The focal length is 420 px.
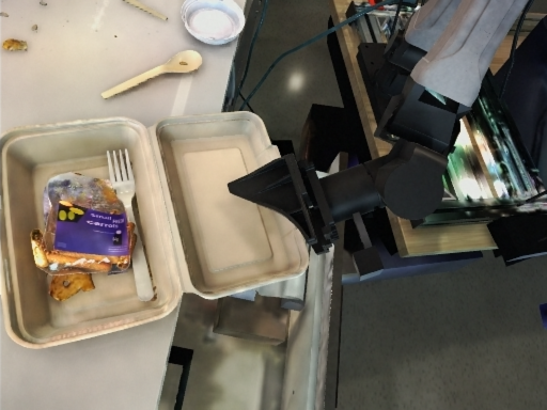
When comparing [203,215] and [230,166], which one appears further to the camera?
[230,166]

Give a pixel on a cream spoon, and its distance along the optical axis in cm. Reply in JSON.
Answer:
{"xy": [174, 65], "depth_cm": 59.1}

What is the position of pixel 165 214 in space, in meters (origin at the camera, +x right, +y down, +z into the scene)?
(-0.118, 0.010, 0.456)

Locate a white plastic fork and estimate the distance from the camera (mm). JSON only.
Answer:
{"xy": [128, 191], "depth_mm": 501}

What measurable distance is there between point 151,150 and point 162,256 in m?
0.126

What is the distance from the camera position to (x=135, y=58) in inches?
23.11

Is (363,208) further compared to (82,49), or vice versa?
(82,49)

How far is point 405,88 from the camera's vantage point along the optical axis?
1.570 feet

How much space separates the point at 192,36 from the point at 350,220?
2.555ft

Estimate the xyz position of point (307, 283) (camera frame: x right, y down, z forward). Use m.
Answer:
(0.068, 0.158, 0.847)

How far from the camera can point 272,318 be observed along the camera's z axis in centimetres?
84.1

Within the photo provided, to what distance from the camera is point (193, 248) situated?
476mm

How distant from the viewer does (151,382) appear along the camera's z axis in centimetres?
42.8

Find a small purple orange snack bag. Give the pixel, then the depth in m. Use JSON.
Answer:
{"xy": [105, 242], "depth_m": 0.432}

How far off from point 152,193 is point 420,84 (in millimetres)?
310

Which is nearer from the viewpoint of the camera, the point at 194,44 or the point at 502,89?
the point at 194,44

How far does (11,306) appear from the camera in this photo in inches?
15.35

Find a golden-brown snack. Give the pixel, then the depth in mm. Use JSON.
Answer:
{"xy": [74, 284], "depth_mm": 442}

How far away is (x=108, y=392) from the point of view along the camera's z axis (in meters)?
0.417

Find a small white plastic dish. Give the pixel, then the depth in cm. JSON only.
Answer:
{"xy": [225, 15], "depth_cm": 65.5}

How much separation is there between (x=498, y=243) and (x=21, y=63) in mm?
787

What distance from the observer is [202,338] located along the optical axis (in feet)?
2.875
